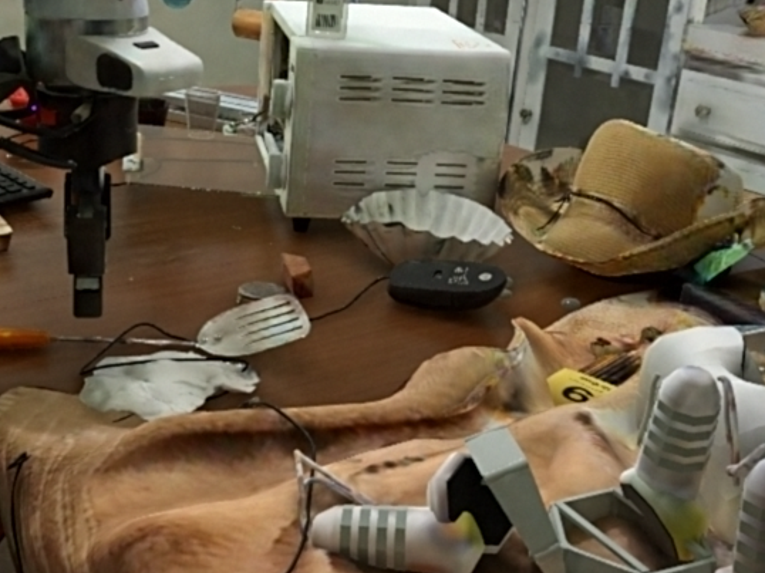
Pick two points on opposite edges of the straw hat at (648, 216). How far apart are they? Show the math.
Real size ≈ 15.0 cm
Edges: (619, 282), (683, 142)
Size in the image = sqrt((683 - 619)^2 + (282 - 142)^2) = 154 px
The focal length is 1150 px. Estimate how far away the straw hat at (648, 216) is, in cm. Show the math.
Depth = focal length * real size / size in the image = 1150 * 15.0 / 154 = 112.0 cm
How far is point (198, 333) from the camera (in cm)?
95.5
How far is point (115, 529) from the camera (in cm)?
64.1
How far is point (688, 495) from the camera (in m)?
0.642
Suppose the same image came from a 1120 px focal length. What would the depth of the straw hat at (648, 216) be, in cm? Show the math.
Depth = focal length * real size / size in the image = 1120 * 15.0 / 154 = 109.1 cm
